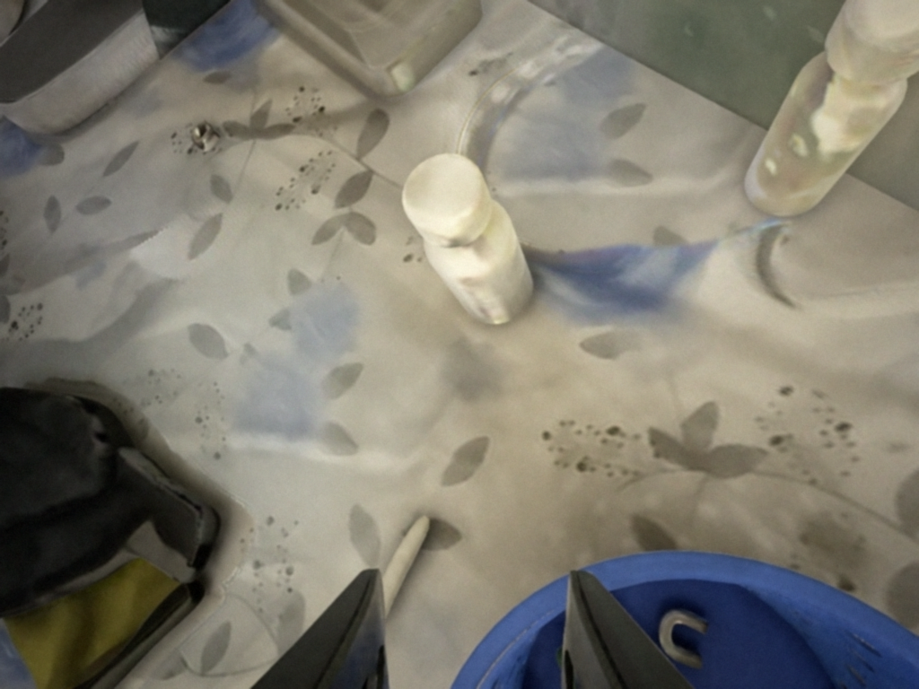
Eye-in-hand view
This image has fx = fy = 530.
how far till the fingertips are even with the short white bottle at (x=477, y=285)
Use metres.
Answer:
0.151m
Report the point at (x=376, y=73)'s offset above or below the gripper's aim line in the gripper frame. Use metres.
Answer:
0.119m up
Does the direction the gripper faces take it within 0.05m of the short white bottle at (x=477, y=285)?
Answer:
yes
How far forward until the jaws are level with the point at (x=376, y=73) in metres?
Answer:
0.277m
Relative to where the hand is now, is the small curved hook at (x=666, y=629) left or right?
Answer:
right
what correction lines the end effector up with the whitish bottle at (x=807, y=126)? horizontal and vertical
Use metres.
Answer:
0.125m to the right and 0.084m up
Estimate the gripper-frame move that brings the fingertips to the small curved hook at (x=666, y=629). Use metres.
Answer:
0.080m to the right, 0.107m down and 0.091m forward
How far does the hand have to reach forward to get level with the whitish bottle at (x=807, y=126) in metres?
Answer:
0.146m
